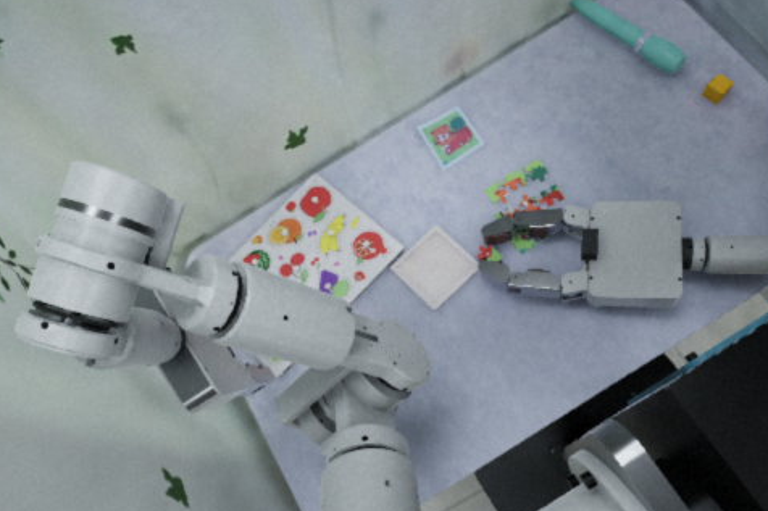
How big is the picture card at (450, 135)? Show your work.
Physical size ~ 8.6 cm
Opposite edges: (429, 149), (470, 123)
Size in pixels = sqrt((470 - 429)**2 + (149 - 123)**2) = 49 px
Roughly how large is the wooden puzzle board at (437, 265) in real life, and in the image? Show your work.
Physical size ~ 10.6 cm
Opposite edges: (413, 290), (458, 245)
Size in pixels = sqrt((458 - 413)**2 + (290 - 245)**2) = 64 px
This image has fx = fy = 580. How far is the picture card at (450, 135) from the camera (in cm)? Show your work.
Depth = focal length * physical size / size in pixels = 580 * 8.6 / 49 = 101.8 cm
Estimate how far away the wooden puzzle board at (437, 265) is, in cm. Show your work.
Depth = focal length * physical size / size in pixels = 580 * 10.6 / 64 = 96.1 cm
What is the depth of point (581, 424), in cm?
132.4
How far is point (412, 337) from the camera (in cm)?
66.3
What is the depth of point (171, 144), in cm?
84.5
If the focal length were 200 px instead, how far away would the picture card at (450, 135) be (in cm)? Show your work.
Depth = focal length * physical size / size in pixels = 200 * 8.6 / 49 = 35.1 cm
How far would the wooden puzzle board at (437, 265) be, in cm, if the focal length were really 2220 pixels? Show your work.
Depth = focal length * physical size / size in pixels = 2220 * 10.6 / 64 = 367.7 cm
